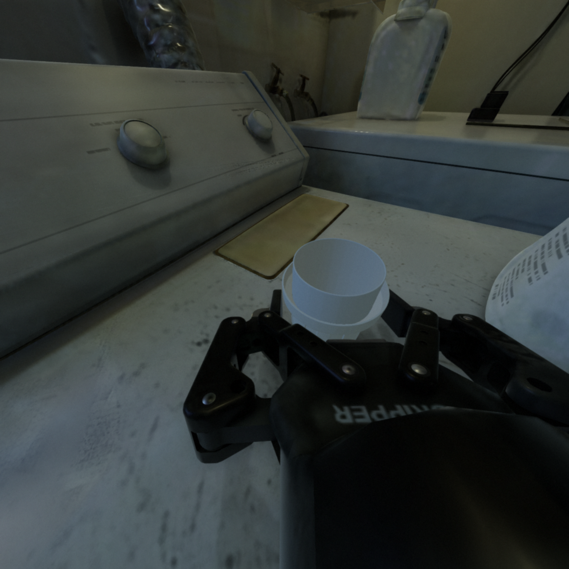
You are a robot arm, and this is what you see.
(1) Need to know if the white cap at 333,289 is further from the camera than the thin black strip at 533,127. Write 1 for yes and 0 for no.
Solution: 0
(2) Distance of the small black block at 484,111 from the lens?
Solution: 49.2 centimeters
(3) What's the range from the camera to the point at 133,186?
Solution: 18.2 centimeters
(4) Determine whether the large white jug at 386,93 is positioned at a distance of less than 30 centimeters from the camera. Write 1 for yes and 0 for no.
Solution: 0
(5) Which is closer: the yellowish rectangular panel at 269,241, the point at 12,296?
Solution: the point at 12,296
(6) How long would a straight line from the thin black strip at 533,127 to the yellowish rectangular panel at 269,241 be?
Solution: 63.7 centimeters
